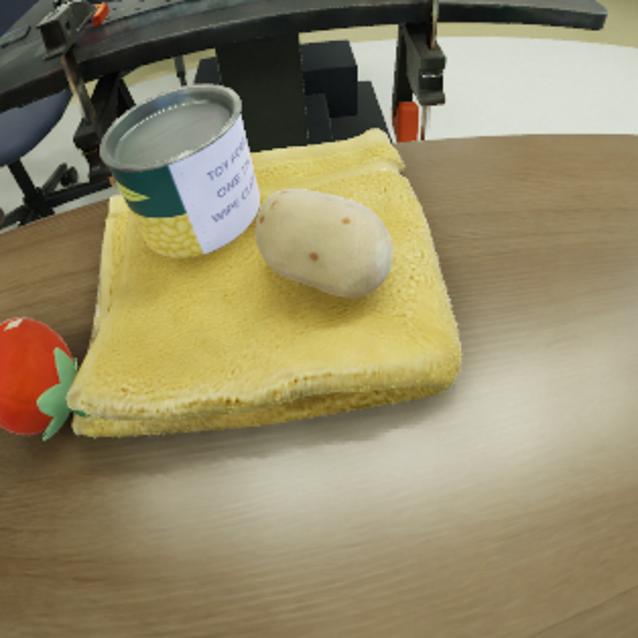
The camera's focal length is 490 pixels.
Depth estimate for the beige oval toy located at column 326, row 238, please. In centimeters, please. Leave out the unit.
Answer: 17.4
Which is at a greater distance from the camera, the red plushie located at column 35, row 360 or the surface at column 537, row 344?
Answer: surface at column 537, row 344
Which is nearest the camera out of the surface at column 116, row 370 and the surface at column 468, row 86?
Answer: surface at column 116, row 370
